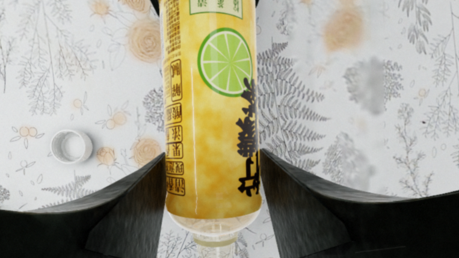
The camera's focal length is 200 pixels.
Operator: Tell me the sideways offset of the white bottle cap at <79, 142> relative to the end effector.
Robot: left by 13.0cm
